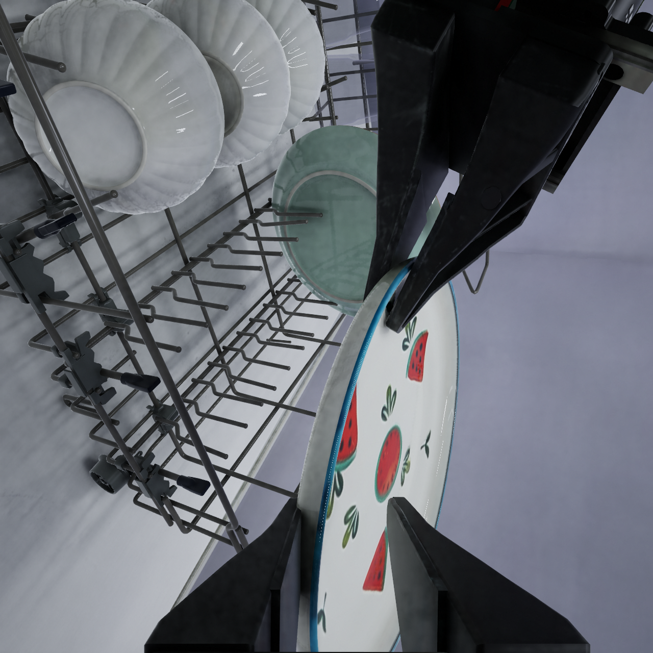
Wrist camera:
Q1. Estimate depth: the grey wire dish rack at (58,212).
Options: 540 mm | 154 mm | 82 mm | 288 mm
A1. 288 mm

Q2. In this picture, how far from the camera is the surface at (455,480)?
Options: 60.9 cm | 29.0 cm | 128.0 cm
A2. 60.9 cm

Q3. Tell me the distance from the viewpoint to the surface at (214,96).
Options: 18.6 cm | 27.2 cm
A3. 27.2 cm

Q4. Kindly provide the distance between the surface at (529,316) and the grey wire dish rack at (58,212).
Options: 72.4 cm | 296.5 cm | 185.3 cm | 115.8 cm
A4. 72.4 cm

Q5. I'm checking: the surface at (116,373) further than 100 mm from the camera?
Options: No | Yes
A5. Yes

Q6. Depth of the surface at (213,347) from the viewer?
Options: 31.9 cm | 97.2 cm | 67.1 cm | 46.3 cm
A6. 46.3 cm

